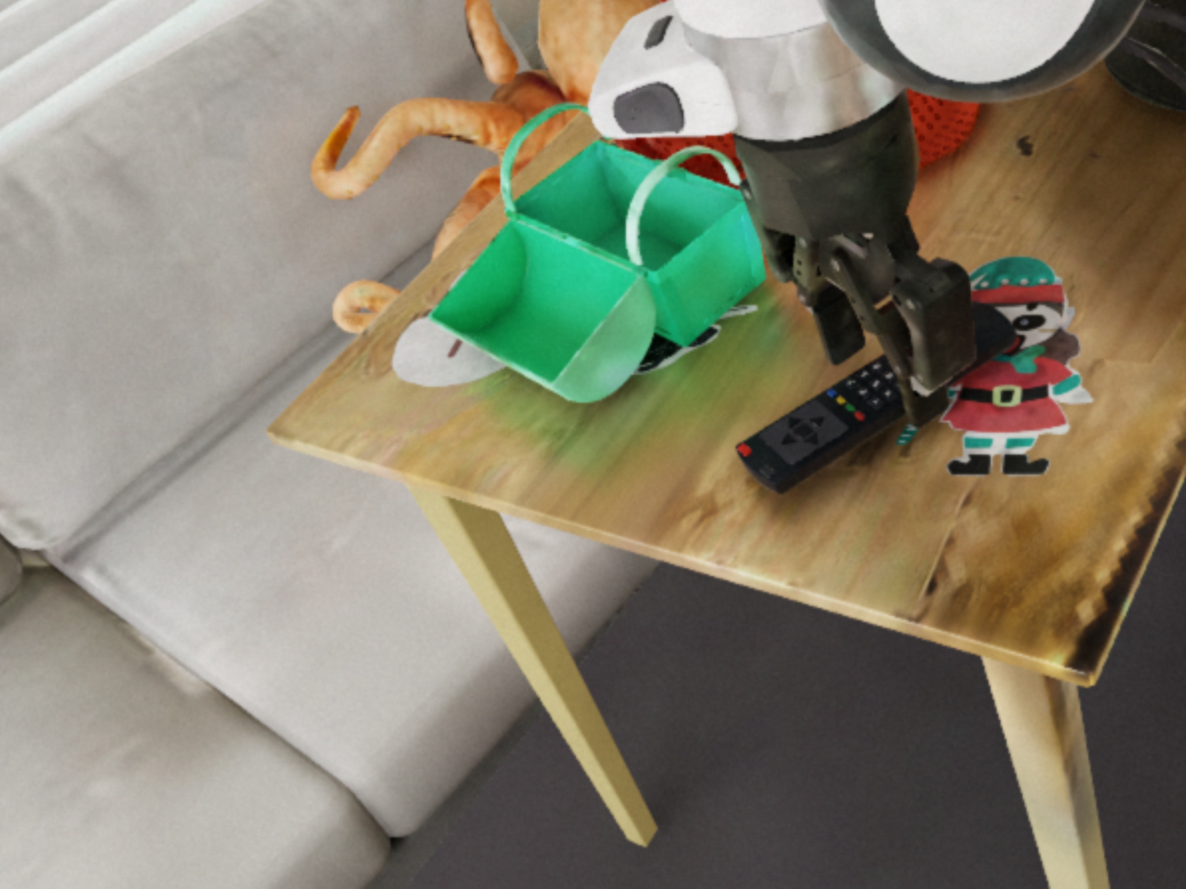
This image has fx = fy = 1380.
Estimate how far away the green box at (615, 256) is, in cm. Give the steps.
Real size: about 13.4 cm
Edge pixels: (553, 390), (661, 159)
Apparent size = sqrt((661 - 553)^2 + (390 - 159)^2) = 255 px
Depth = focal length * real size / apparent size = 1380 * 13.4 / 255 = 72.5 cm
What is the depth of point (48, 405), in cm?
153.2
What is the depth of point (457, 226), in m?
1.587
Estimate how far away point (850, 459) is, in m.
0.678
